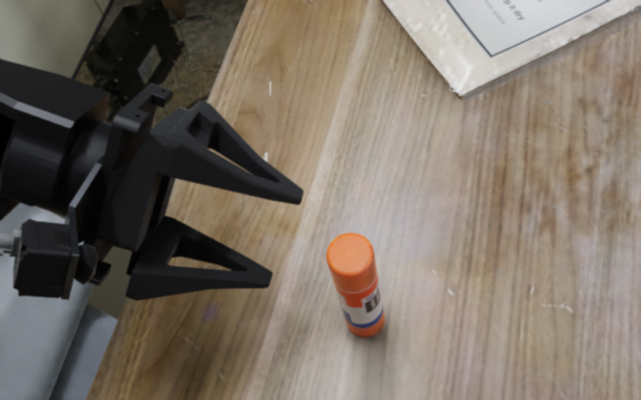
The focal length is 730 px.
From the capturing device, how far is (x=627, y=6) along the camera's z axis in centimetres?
58.4

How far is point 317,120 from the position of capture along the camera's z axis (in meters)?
0.577

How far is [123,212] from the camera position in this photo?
0.377 m

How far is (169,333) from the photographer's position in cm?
50.5

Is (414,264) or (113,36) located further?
(113,36)

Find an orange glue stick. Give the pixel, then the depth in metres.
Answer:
[354, 305], 0.431 metres

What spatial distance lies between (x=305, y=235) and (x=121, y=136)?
0.651 feet

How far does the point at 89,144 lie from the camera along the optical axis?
38.1cm

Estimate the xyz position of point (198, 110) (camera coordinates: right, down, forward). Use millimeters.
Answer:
(-67, -49, 398)

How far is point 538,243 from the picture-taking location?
50.1 centimetres

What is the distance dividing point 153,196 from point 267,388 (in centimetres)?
16.7

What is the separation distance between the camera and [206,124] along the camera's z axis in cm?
40.0

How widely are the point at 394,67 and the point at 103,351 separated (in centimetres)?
48.8

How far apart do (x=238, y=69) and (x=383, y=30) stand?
0.127 metres

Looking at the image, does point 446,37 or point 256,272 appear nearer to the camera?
point 256,272

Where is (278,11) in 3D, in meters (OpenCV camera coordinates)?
(-0.037, -0.167, 0.641)

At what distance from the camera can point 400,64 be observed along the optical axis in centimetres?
59.4
